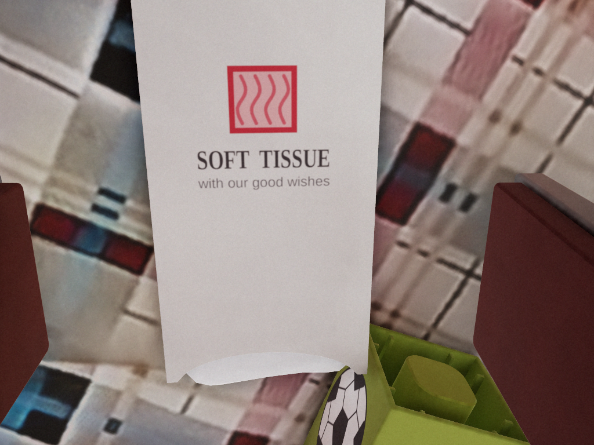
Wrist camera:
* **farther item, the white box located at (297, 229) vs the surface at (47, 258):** The surface at (47, 258).
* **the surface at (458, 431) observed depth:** 111 mm.
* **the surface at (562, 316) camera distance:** 55 mm.
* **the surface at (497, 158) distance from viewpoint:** 125 mm.
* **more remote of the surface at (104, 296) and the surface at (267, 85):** The surface at (104, 296).
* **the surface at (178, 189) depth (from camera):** 103 mm.
